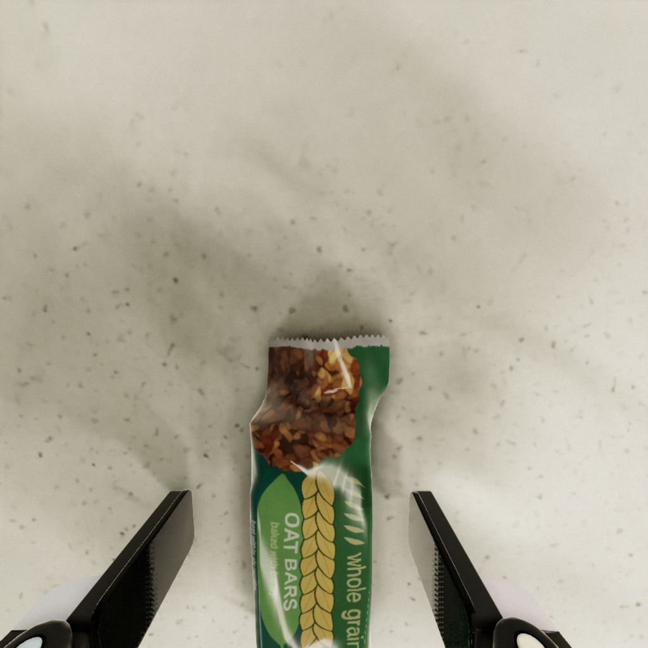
sensor-to-surface at (245, 560) distance: 103 mm
viewer distance to the green packet at (327, 395): 83 mm
the surface at (45, 558) depth value: 103 mm
the surface at (77, 552) depth estimate: 103 mm
the surface at (542, 249) distance from lens: 96 mm
lens-to-surface at (282, 535) distance: 78 mm
